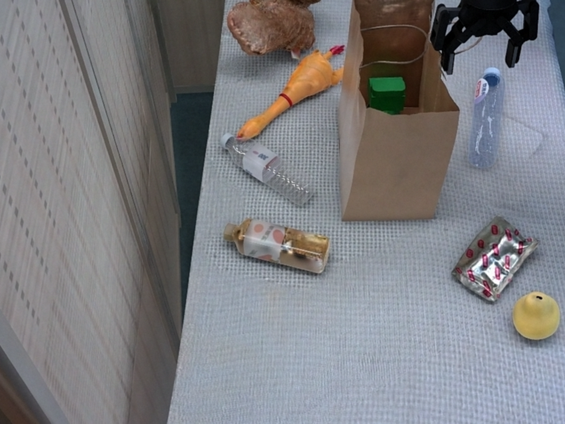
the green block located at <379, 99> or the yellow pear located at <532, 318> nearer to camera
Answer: The yellow pear.
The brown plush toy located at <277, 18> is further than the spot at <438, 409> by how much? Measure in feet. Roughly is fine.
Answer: 1 foot.
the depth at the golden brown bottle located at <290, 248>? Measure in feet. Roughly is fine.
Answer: 4 feet.
